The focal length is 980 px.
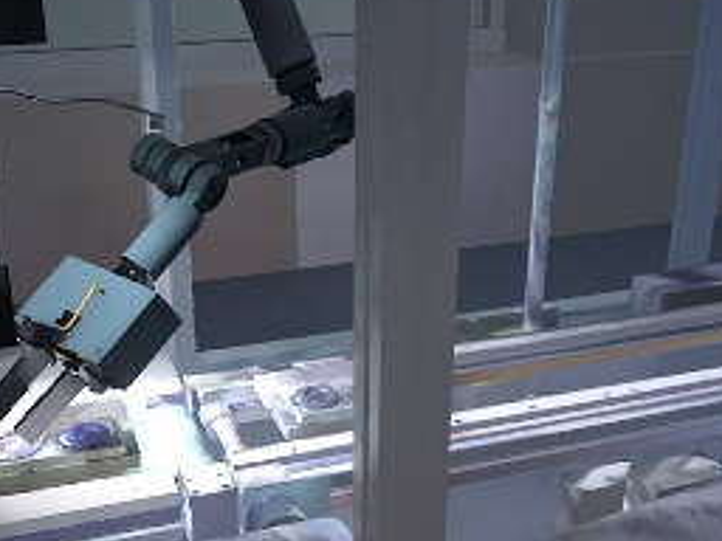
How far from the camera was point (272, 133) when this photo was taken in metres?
1.077

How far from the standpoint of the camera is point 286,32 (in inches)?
49.00

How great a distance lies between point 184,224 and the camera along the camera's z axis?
3.048 ft

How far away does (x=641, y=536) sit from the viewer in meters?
0.555

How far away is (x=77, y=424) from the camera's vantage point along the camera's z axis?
913mm

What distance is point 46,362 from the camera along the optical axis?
0.906m

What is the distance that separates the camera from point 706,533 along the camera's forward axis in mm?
559

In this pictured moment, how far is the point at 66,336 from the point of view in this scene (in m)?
0.867

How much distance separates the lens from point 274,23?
4.078 ft
